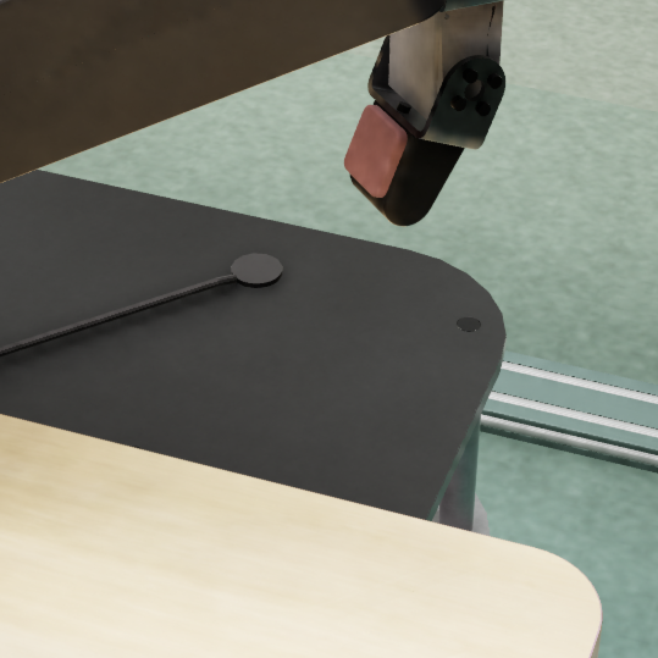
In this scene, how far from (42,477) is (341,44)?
251 millimetres

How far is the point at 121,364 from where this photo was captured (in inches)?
40.63

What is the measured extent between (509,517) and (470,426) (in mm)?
538

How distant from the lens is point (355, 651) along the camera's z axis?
55.6cm

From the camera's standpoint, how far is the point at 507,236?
71.40 inches

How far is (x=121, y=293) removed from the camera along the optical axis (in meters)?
1.079

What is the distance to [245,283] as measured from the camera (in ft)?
3.556

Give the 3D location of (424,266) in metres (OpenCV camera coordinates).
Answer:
(0.052, -0.034, 1.101)

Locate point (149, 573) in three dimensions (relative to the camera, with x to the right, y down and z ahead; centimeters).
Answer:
(-5.1, 7.0, 57.8)

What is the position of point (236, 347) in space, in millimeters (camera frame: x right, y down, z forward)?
(-48, 9, 1044)

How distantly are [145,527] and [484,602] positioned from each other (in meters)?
0.102

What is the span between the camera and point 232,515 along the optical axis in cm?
59.7

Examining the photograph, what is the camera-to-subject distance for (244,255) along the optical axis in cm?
110.2

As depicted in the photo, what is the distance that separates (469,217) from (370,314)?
78.2cm

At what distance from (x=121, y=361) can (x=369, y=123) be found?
19.52 inches

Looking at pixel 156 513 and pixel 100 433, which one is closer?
pixel 156 513

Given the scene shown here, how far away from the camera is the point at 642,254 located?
1.794 metres

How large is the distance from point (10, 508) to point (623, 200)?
4.347 feet

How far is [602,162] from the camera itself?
75.19 inches
